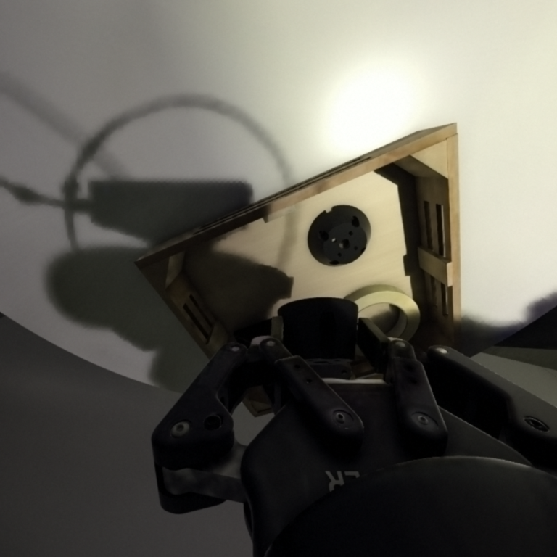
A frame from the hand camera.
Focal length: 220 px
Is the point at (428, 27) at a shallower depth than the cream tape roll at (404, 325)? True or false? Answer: True.
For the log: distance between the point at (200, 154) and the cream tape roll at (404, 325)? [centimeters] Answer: Around 32.3 centimeters.
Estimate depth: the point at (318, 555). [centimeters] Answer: The camera is 3.3 centimeters from the point at (318, 555).
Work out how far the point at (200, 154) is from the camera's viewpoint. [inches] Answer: Its depth is about 8.7 inches.
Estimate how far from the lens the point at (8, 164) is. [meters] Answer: Maybe 0.219 meters.
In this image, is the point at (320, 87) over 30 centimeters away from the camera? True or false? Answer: False.
